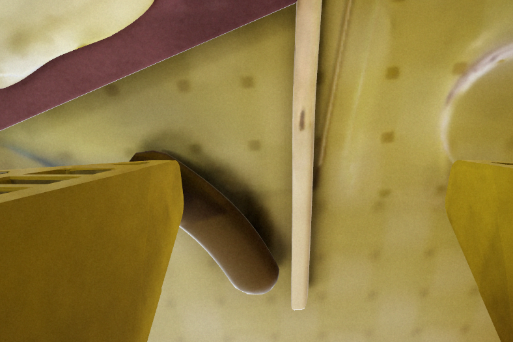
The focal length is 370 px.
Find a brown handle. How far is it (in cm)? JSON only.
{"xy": [243, 253], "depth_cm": 13.4}
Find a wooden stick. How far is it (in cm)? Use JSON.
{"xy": [309, 14], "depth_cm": 9.9}
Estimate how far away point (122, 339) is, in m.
0.06
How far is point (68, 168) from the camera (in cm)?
7.0
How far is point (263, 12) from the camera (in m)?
0.10
